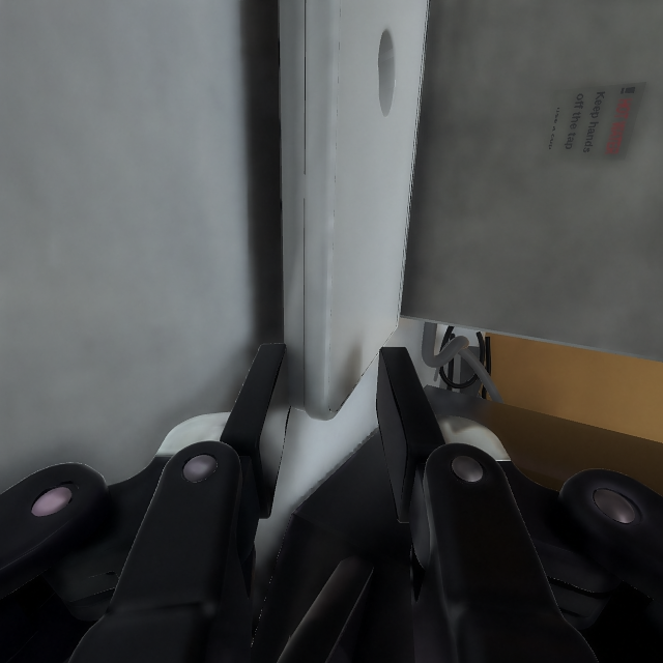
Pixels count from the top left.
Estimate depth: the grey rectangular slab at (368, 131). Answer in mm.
It's roughly 87 mm from the lens.

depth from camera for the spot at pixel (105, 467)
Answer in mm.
I'd say 73 mm.

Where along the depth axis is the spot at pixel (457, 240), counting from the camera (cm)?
That's 15.8 cm.

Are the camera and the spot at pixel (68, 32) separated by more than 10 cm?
no

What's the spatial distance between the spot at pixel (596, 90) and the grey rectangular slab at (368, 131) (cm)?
10.0 cm

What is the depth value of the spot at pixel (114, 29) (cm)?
Its depth is about 6.0 cm.

